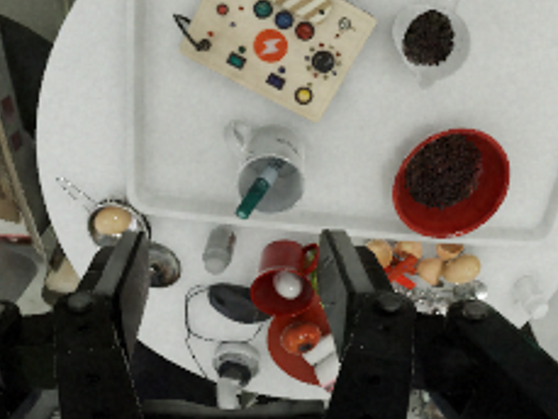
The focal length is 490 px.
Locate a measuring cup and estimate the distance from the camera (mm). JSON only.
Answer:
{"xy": [449, 69], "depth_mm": 520}

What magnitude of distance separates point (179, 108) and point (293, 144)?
16.3 cm

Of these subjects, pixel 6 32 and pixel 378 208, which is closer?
pixel 378 208

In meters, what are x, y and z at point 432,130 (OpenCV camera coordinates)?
(0.209, -0.102, 0.635)

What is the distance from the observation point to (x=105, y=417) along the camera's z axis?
0.218 ft

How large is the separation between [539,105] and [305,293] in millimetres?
430

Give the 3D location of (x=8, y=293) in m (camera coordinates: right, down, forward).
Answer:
(-0.548, 0.193, 0.896)

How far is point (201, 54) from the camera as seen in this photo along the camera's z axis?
1.844 ft

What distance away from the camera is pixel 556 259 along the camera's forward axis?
750 millimetres

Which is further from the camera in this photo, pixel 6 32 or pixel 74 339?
pixel 6 32

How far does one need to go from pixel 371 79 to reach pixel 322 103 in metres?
0.07

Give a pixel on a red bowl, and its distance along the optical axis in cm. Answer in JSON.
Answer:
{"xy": [452, 222], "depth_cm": 66.5}

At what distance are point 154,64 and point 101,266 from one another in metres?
0.53

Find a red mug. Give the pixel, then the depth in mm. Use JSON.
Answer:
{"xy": [291, 261], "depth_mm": 687}

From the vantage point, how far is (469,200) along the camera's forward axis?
0.67 metres

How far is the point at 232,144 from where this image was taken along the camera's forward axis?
56.6 centimetres

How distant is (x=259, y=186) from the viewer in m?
0.58

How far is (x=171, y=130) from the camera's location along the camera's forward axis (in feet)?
2.12

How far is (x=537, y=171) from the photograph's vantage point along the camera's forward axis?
0.66m
